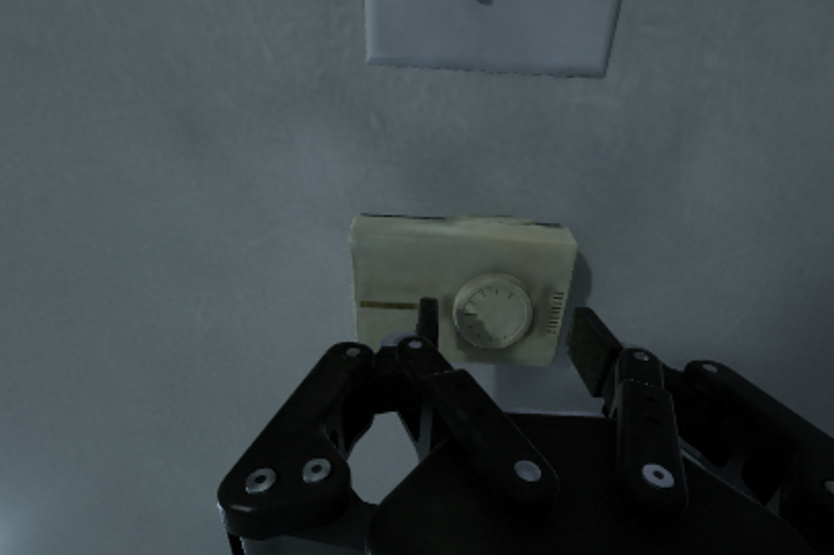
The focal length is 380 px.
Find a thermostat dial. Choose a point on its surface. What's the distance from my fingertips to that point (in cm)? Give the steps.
Where the fingertips would meet: pixel (504, 316), depth ≈ 17.1 cm
Thermostat dial: pixel (505, 297), depth ≈ 18.4 cm
Ahead = object depth - fingertip depth = 18.4 - 17.1 = 1.3 cm
Right of the fingertips ≈ 0.4 cm
Down from the fingertips ≈ -0.9 cm
Straight-line distance = √(ahead² + right² + down²) = √(1.3² + 0.4² + (-0.9)²) = 1.6 cm
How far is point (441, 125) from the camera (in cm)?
19.3
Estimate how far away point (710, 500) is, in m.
0.077
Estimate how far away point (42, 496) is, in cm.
31.7
